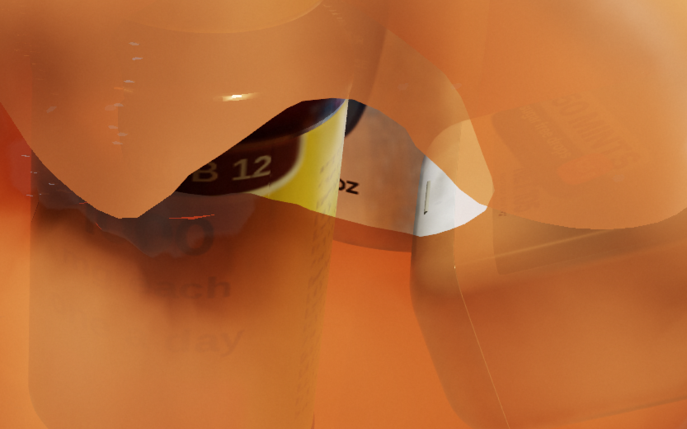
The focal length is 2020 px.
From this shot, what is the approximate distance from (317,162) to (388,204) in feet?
0.32

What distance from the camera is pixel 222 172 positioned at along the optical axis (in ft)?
0.97

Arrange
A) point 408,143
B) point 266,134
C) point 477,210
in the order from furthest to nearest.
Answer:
1. point 408,143
2. point 477,210
3. point 266,134

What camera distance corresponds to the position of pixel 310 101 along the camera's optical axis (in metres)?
0.30

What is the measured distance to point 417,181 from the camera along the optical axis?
0.40 m

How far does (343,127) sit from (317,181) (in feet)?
0.03

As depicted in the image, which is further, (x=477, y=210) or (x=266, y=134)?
(x=477, y=210)

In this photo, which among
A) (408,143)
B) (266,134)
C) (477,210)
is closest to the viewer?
(266,134)

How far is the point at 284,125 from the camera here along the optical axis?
29.6 centimetres

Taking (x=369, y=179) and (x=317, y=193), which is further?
(x=369, y=179)

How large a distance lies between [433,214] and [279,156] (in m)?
0.06

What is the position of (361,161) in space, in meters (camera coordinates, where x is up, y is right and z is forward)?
(0.010, 0.004, 0.398)

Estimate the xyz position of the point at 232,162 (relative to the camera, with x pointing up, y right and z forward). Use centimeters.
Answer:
(0.8, -1.6, 29.5)

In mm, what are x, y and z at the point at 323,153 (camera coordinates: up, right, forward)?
(9, -3, 307)

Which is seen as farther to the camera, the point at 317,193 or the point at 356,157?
the point at 356,157

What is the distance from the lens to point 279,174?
30.1 cm

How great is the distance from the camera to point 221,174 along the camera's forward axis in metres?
0.30

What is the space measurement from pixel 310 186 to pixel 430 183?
0.199 ft

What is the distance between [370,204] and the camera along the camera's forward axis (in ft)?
1.32

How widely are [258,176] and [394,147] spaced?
99 mm

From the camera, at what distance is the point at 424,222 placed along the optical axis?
35.4 cm

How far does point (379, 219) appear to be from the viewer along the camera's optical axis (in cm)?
40.5
